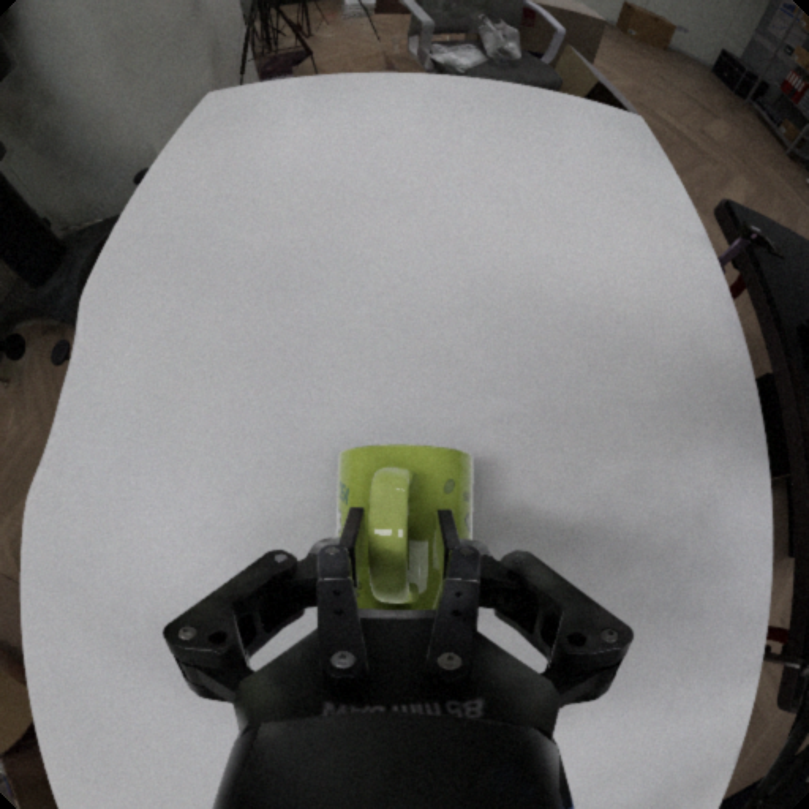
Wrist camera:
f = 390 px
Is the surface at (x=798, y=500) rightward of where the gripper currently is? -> yes
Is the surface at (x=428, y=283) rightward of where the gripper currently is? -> yes
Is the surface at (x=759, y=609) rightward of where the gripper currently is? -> yes
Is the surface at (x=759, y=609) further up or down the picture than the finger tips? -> In the picture, the surface at (x=759, y=609) appears further down.
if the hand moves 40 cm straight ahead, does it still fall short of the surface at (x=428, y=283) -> no
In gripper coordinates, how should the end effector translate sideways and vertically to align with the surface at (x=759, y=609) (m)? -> Shift 0.37 m right and 0.16 m down.
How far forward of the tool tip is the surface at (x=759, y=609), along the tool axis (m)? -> Around 0.02 m forward.
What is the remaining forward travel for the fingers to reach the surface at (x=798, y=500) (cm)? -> About 6 cm.
